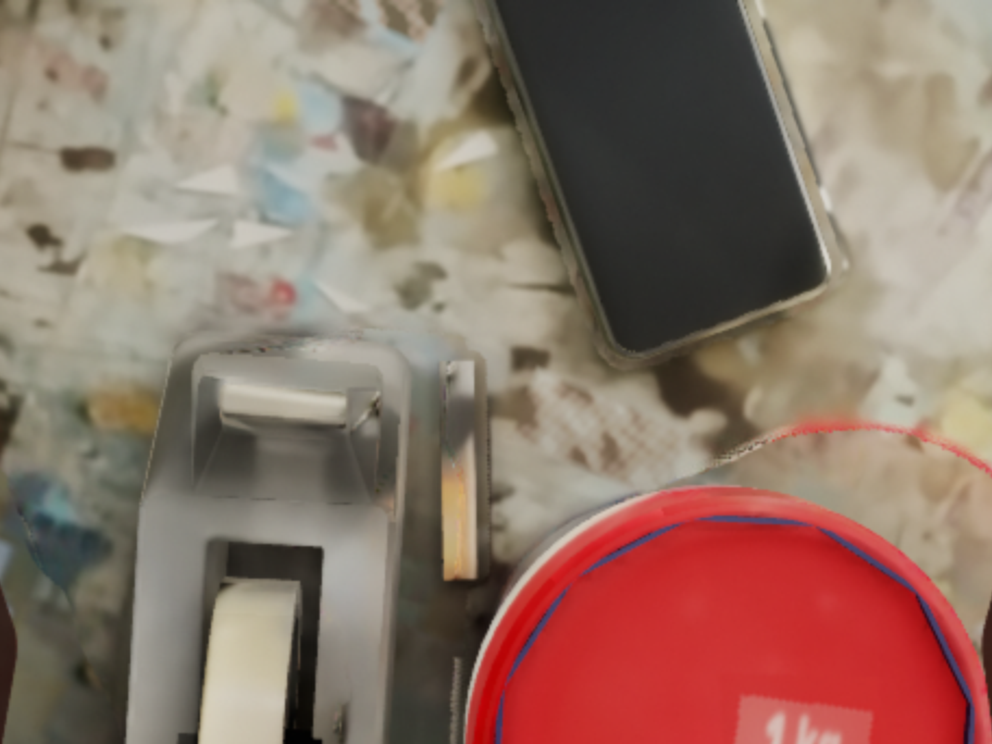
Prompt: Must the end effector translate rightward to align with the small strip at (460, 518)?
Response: no

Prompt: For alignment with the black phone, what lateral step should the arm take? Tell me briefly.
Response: For the black phone: 1.9 inches right.

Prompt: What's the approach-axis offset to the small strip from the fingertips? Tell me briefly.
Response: It's 10.1 inches.

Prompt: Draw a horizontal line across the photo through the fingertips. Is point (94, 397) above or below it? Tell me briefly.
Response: In the photo, point (94, 397) is above the fingertips.

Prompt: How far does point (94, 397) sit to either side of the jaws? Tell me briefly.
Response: About 5.3 inches left, I think.

